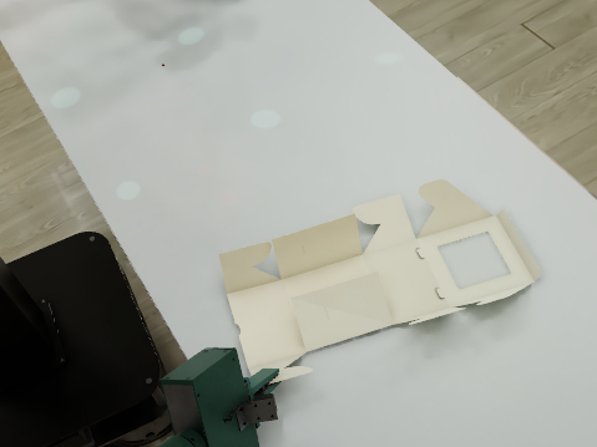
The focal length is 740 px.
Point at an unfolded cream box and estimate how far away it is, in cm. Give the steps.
Pixel: (325, 300)
Edges: (235, 323), (514, 226)
Size in pixels = √((514 - 235)² + (323 - 226)²) = 295 px
Physical size ≈ 41.5 cm
Distance from the camera = focal length × physical size / size in pixels = 740 × 41.5 / 295 = 104.1 cm
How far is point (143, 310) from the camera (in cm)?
203.5
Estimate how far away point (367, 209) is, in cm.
106.5
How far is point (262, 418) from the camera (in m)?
0.84
